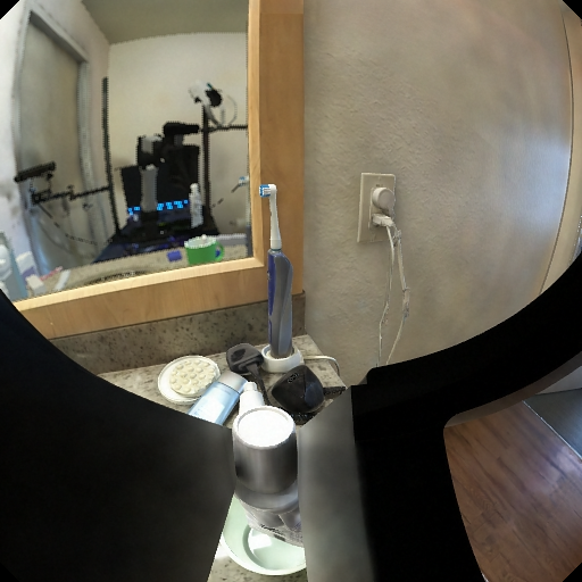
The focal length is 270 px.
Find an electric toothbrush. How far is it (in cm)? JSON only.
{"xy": [280, 329], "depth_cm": 35.2}
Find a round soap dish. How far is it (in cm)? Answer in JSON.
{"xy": [164, 374], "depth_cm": 35.4}
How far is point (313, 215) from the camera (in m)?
0.39
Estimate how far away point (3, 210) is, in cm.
20.9
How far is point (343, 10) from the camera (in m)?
0.24
